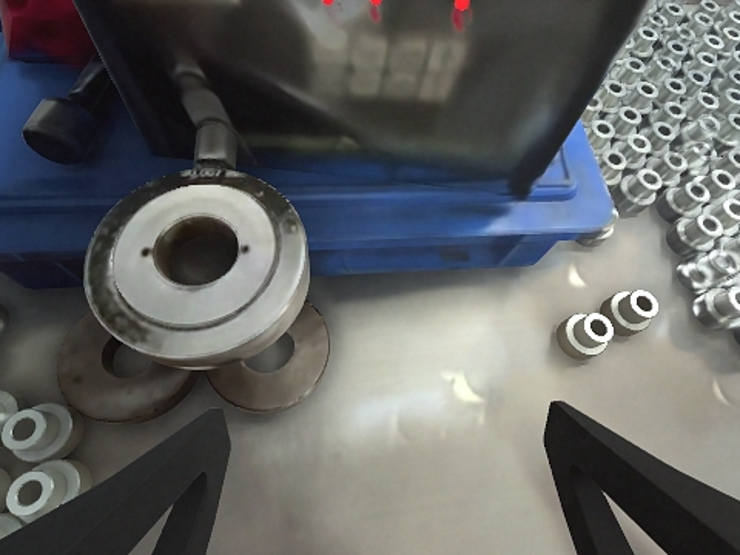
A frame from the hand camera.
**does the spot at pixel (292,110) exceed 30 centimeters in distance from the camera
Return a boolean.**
False

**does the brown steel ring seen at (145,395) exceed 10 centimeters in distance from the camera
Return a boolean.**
True

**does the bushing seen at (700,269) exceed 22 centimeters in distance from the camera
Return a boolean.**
True

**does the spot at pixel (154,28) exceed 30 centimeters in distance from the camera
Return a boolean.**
False

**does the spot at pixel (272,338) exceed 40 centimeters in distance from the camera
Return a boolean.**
False

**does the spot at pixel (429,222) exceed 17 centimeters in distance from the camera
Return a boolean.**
True

